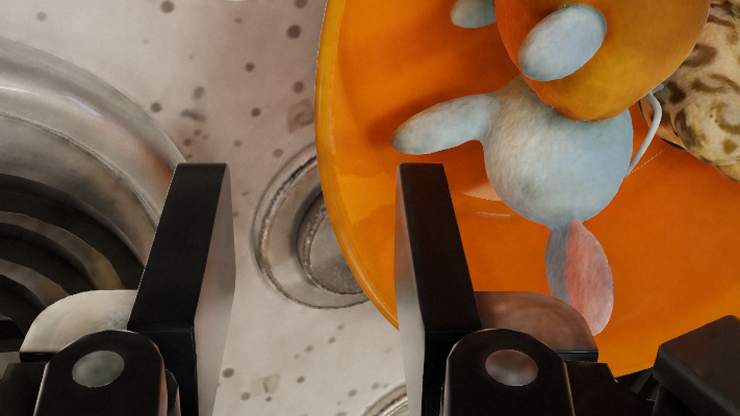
[request] how far is the blue orange plush toy at (623, 22) away from the gripper tips
[reply] 2.6in from the fingertips.
[request] How far off is pixel (711, 256) from the fingertips in each gripper direction?
[reply] Travel 3.8in to the right, 2.4in down and 2.8in forward.
[request] Which of pixel (532, 153) and pixel (499, 280) is closer to the fingertips?
[reply] Nearer: pixel (532, 153)
